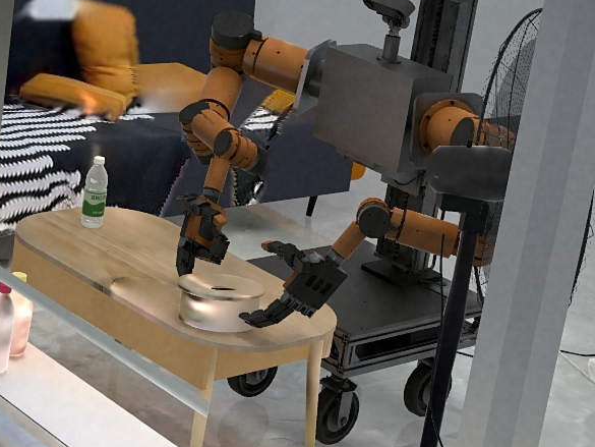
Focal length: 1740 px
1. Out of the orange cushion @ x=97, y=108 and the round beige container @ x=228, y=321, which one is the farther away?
the orange cushion
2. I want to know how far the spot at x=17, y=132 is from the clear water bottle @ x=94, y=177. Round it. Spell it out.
one hundred twelve centimetres
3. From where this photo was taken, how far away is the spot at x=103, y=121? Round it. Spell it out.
six hundred nineteen centimetres
